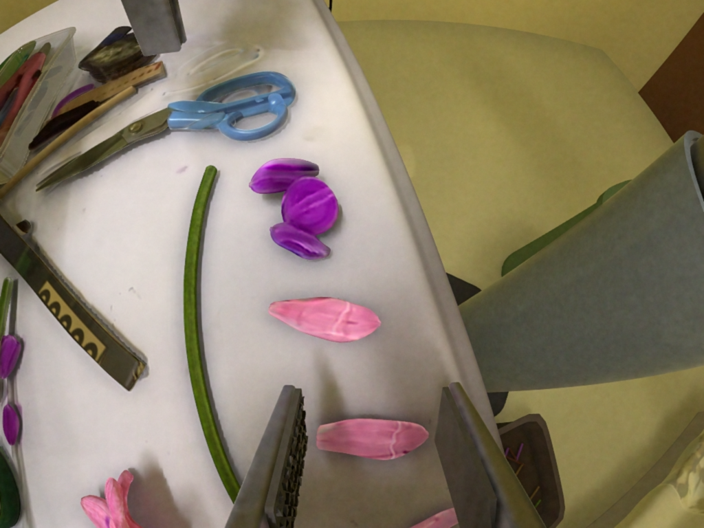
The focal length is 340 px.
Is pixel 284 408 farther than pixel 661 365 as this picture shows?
No

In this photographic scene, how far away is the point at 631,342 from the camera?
7.58 inches

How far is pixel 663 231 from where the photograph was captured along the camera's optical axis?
0.15 metres

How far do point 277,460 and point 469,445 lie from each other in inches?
1.93

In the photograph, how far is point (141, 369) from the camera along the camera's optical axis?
143mm

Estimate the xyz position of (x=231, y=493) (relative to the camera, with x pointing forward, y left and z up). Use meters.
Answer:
(0.124, 0.055, -0.105)

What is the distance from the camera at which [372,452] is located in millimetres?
140

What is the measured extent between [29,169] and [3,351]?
0.14 meters

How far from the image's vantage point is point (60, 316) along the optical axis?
144 millimetres

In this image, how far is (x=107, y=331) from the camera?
0.481ft

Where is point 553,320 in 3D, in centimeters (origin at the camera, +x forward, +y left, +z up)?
(27.6, -18.8, -5.3)

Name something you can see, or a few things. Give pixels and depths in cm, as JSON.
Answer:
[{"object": "dark curved strip", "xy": [51, 292], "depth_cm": 14.7}, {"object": "wooden stick", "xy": [97, 111], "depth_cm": 19.4}, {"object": "clear plastic box", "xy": [18, 144], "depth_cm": 16.3}, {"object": "pink petal", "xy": [342, 322], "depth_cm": 16.3}, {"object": "blue-handled scissors", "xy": [199, 110], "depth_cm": 19.4}, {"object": "green stem", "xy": [216, 449], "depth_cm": 13.1}]

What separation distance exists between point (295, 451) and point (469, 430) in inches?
1.93

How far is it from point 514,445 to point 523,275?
590 millimetres

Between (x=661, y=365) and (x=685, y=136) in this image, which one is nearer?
(x=685, y=136)

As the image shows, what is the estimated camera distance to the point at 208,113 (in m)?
0.20

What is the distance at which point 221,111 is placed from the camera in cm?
19.6
